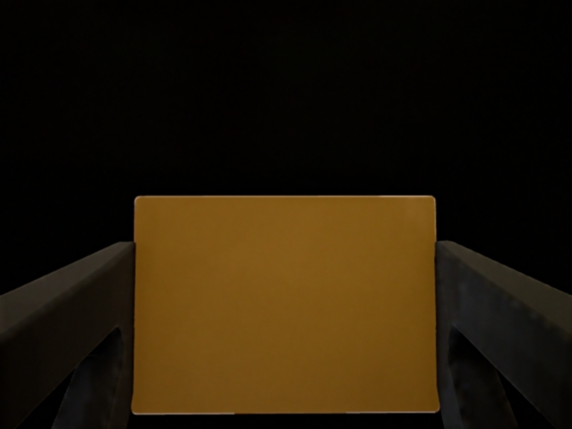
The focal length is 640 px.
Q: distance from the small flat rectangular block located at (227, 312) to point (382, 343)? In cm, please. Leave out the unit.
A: 2.5
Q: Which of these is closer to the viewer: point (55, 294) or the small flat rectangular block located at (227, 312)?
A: point (55, 294)
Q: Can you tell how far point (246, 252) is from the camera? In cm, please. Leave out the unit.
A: 10.0
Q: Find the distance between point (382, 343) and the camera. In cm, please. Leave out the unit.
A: 9.9
